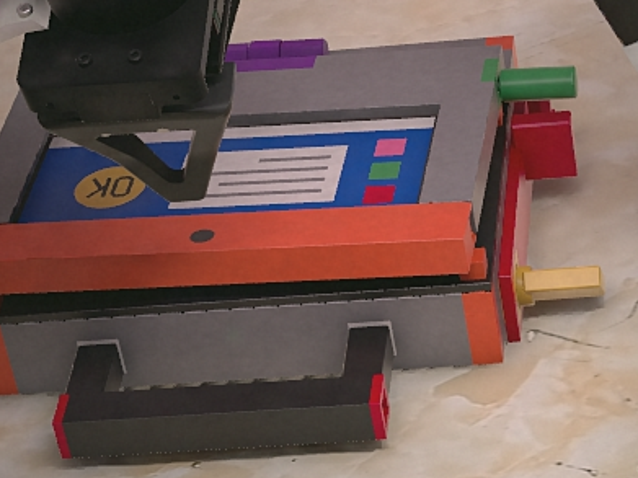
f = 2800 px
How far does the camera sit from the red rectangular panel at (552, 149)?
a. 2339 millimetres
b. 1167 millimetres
b
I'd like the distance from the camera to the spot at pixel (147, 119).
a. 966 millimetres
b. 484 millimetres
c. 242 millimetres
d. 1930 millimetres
a
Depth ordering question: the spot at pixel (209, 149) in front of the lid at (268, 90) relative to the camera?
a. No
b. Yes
b
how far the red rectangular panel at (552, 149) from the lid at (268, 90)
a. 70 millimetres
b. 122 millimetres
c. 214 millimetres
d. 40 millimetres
b
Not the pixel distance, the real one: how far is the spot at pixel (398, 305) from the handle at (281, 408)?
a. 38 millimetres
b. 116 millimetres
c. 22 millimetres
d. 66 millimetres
d
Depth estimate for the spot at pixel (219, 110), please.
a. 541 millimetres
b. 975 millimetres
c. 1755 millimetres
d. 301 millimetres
b
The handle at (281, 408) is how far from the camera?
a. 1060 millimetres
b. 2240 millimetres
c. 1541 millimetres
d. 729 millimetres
a
